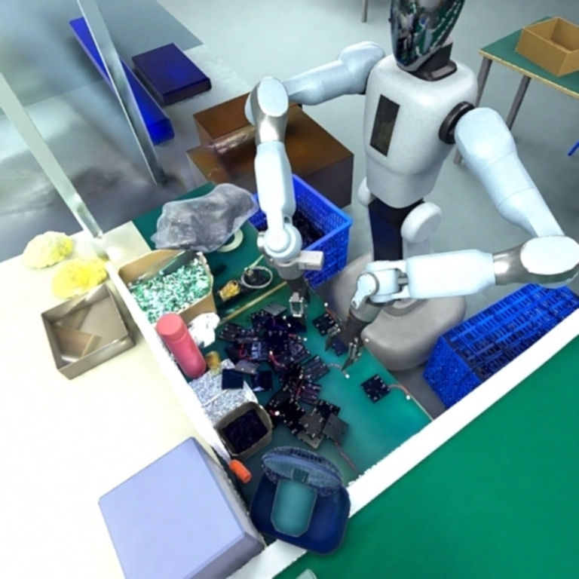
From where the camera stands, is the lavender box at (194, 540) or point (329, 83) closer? the lavender box at (194, 540)
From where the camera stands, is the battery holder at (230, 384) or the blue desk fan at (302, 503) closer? the blue desk fan
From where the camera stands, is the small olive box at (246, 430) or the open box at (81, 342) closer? the small olive box
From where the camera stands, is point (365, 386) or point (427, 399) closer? point (365, 386)
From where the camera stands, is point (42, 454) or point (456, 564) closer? point (456, 564)
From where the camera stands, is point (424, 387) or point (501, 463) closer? point (501, 463)
